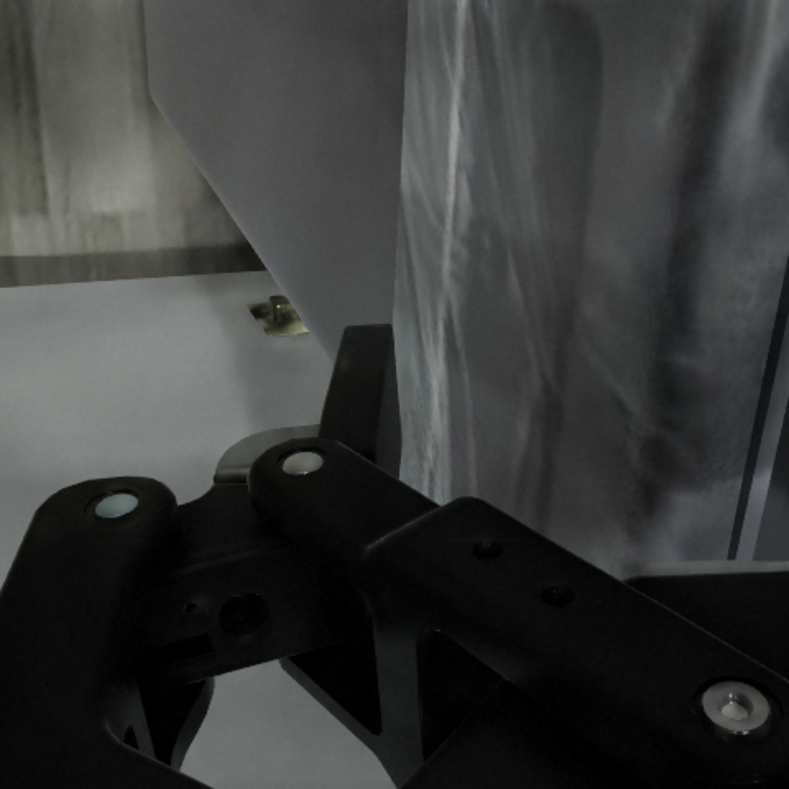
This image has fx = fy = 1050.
With respect to the gripper tips, the lateral displacement of the spot at pixel (250, 696) is 11.9 cm left.
To reach the spot at pixel (257, 148), the hand has to go left.
Per the wrist feed, pointing the jaws at the spot at pixel (250, 696) needs a move down.
Ignoring sideways offset, the spot at pixel (257, 148) is ahead of the fingertips along the approach axis by 29.4 cm.
In the gripper's forward direction, the gap from the tips to the spot at pixel (250, 696) measures 15.0 cm.
